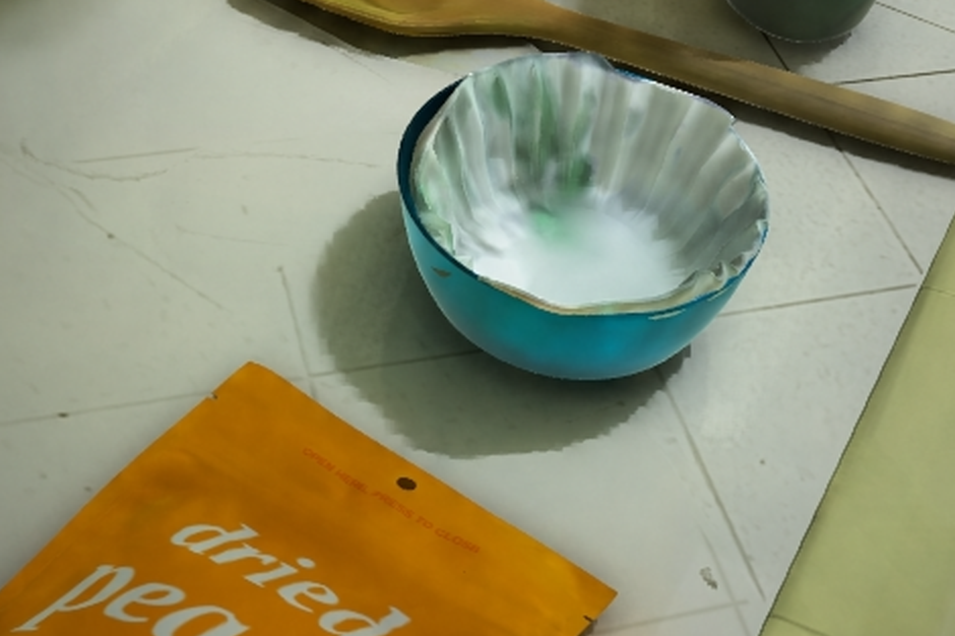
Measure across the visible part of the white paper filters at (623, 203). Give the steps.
Physical span: about 11.1 cm
Opposite edges: (429, 122), (755, 259)
Span in the image = sqrt((755 - 429)^2 + (259 - 122)^2) = 354 px
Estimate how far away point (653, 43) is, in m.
0.58
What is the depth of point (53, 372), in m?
0.45
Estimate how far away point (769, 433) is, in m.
0.46
